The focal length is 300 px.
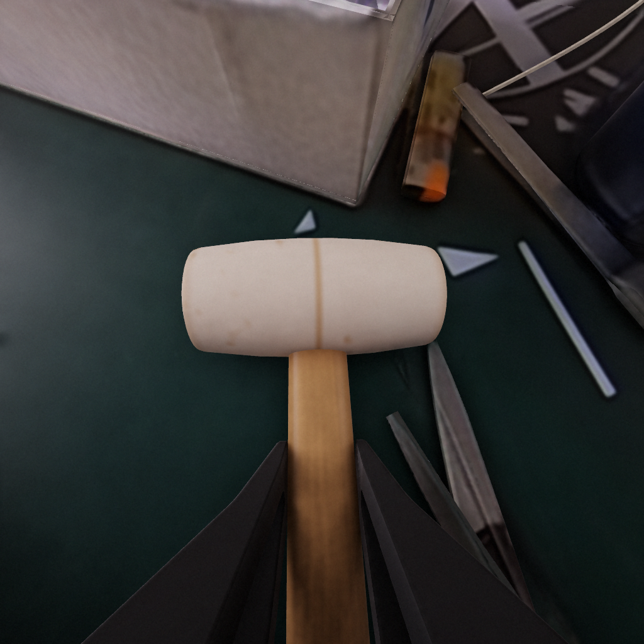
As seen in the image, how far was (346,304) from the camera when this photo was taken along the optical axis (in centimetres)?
9.4

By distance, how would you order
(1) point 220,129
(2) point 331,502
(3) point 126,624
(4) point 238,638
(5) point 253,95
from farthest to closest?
(1) point 220,129, (5) point 253,95, (2) point 331,502, (4) point 238,638, (3) point 126,624

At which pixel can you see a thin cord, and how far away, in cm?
[556, 56], 15.9 cm

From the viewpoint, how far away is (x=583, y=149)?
0.158 meters

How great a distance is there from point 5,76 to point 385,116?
214 millimetres

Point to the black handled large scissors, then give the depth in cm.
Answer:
[460,440], 12.5 cm

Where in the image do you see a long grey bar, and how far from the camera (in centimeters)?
[622, 265], 13.8 centimeters

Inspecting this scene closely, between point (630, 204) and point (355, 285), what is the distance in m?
0.140

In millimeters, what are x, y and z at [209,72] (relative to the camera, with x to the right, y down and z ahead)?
(-44, -97, 117)

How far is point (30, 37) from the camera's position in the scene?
0.135 meters

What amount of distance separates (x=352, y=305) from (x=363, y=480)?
0.163 feet

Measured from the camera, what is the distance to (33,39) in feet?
0.445

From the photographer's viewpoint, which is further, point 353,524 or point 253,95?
point 253,95

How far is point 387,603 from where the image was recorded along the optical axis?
7.4 centimetres

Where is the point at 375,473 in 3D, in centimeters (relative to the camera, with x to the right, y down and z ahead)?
(1.4, 3.9, 7.7)

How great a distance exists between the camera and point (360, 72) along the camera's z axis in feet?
0.318

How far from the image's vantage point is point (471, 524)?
0.118 meters

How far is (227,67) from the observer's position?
4.42 inches

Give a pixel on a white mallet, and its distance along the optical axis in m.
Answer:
(365, 310), 0.095 m

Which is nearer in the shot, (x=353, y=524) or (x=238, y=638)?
(x=238, y=638)

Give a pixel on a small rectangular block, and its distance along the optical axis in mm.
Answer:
(426, 145), 153 mm

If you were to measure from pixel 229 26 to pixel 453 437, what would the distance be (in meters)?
0.170
